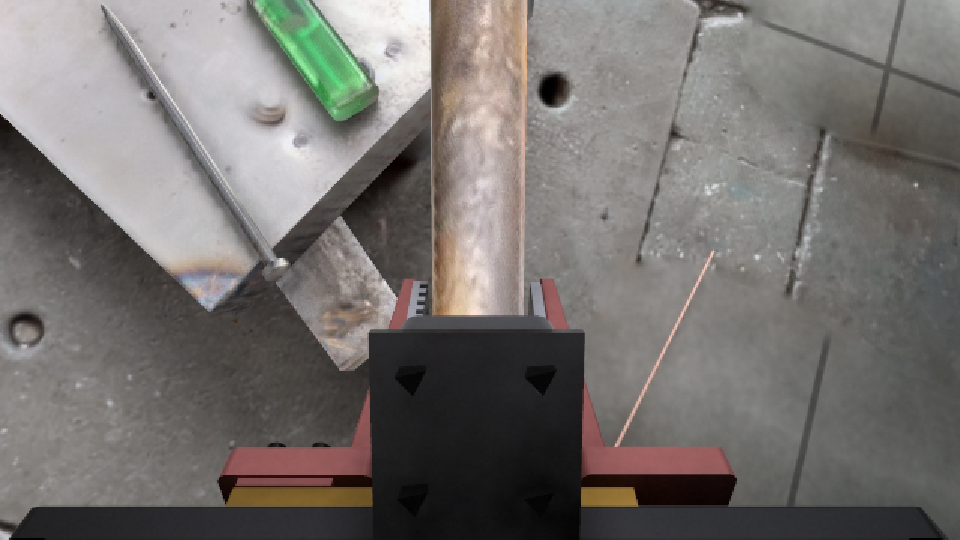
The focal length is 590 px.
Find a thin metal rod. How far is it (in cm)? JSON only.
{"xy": [195, 146], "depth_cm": 24.4}
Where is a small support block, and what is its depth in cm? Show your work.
Pixel: (357, 300)
Edges: (306, 323), (377, 270)
Size in the image = √((377 − 306)² + (323 − 270)²) = 89 px
True size ≈ 3.9 cm
Depth = focal length × true size / size in the image = 590 × 3.9 / 89 = 25.9 cm
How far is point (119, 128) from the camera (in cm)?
25.4
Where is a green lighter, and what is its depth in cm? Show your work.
Pixel: (299, 35)
Edges: (294, 64), (337, 32)
Size in the image = √((337 − 294)² + (64 − 32)²) = 54 px
True size ≈ 2.3 cm
Depth = focal length × true size / size in the image = 590 × 2.3 / 54 = 25.1 cm
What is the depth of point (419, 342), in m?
0.07
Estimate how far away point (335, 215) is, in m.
0.26
